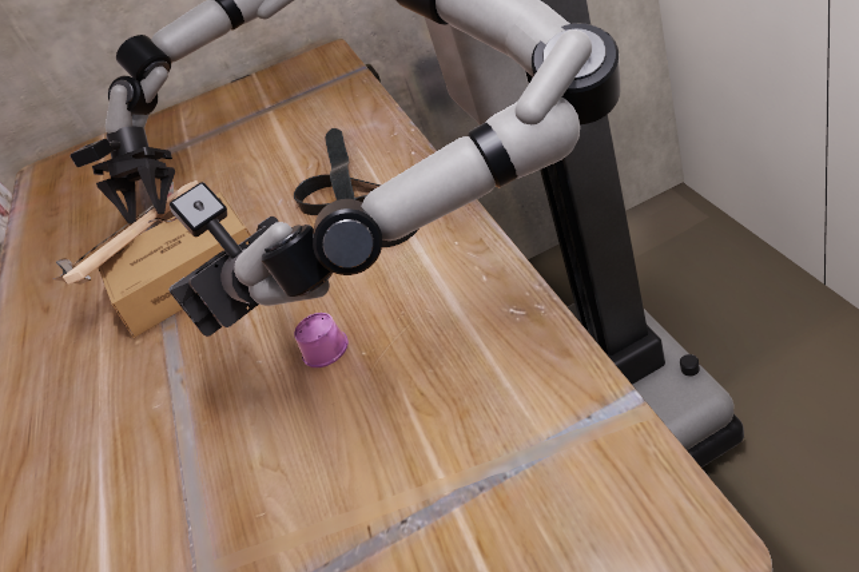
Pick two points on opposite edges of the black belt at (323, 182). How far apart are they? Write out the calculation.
Actual size ≈ 10.3 cm
Edge pixels: (296, 203), (348, 164)
Size in the image = √((348 - 296)² + (203 - 164)²) = 65 px
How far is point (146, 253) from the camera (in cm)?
110.4
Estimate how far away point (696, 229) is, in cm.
225.8
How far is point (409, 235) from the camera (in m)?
1.09
